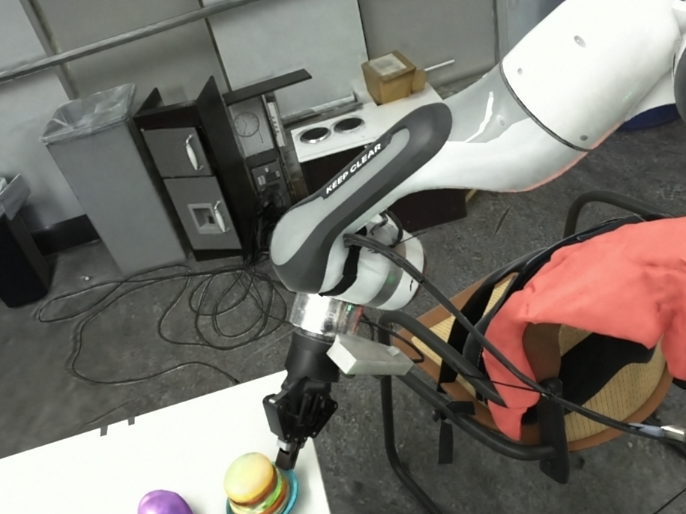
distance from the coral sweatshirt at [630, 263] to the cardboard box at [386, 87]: 1.86 m
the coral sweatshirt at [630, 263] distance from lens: 0.74 m
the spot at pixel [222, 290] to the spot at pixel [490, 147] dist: 2.10 m
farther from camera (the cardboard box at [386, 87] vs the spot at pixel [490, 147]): The cardboard box at [386, 87]
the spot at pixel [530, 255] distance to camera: 1.02 m
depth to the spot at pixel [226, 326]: 2.32 m
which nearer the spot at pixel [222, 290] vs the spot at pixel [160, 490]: The spot at pixel [160, 490]
